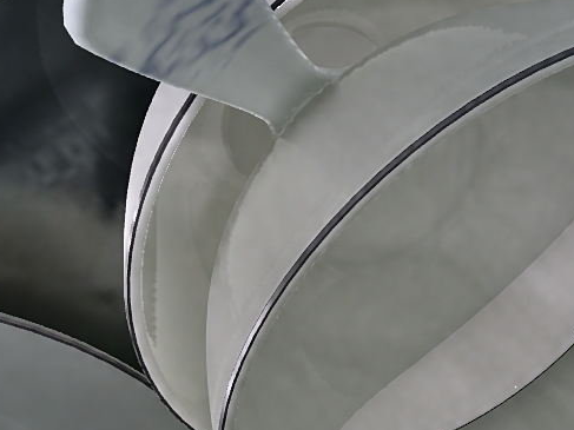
> farther from camera: point <476, 368> than point <222, 277>?
Yes
> Estimate the camera's range to point <543, 86>. Report lengths in cm. Roughly is fine.
16 cm
> From where this photo was taken, how far away is point <383, 297> (cm)? Roughly is fine.
19 cm
> Estimate how far from the lens point <178, 15> is. Report lengths in cm. Roughly is fine.
7 cm
> Depth estimate for point <265, 398>, please. Report lengths in cm. Roughly is fine.
16 cm
> Along the viewing direction, how far away is point <492, 383> (cm)? Roughly is fine.
18 cm
